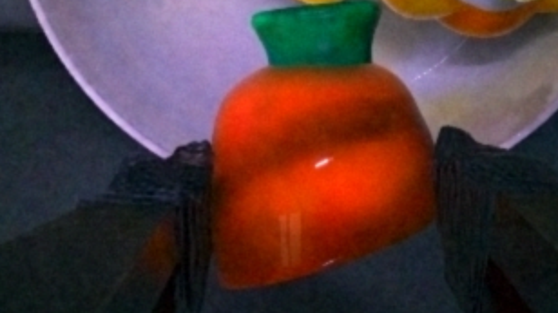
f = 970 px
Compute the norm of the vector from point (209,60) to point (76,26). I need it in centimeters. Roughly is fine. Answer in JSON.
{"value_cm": 3}
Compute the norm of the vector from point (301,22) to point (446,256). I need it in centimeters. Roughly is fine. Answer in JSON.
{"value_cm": 4}
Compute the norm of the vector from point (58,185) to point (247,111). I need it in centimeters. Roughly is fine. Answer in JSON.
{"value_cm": 8}
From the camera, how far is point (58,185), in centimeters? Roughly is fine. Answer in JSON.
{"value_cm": 21}
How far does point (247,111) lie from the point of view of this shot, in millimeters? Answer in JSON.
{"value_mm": 134}
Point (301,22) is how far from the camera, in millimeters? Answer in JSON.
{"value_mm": 133}
